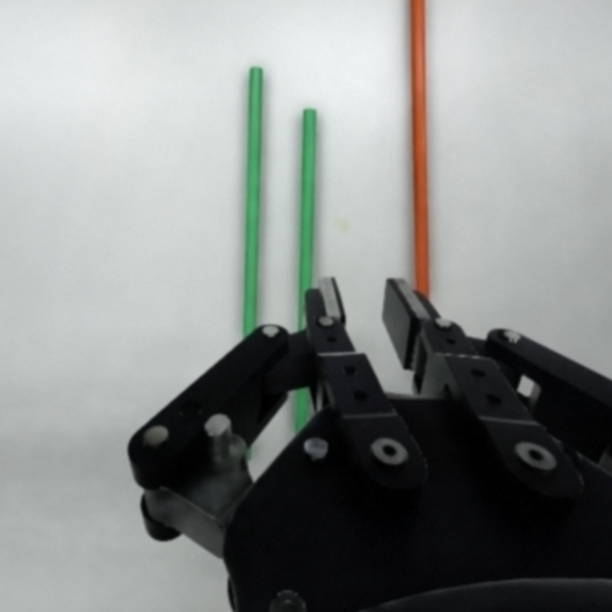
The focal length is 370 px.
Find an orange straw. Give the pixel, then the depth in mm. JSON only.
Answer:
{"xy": [421, 60], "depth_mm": 216}

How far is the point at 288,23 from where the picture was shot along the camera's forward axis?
8.32 inches

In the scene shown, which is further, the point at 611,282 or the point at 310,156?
the point at 611,282

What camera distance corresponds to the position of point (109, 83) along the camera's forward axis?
0.678 ft

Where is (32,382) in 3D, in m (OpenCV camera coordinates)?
(-0.181, 0.049, 0.235)

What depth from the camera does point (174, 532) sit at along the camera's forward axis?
8.8 centimetres

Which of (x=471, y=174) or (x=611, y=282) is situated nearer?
(x=471, y=174)

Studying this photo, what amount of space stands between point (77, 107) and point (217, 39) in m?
0.10

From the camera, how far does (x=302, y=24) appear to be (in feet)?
0.70

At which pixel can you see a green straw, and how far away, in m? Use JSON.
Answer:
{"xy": [307, 213], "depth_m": 0.225}

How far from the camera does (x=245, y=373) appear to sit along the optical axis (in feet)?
0.34

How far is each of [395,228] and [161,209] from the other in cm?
14.9

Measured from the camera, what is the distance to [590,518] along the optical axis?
0.244ft

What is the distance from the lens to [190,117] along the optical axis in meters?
0.21

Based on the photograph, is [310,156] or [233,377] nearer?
[233,377]

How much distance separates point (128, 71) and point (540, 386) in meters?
0.26

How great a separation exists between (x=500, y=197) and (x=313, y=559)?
24.3 centimetres

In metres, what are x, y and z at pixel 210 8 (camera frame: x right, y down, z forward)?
(-0.058, -0.179, 0.205)

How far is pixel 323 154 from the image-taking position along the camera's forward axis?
0.23 m
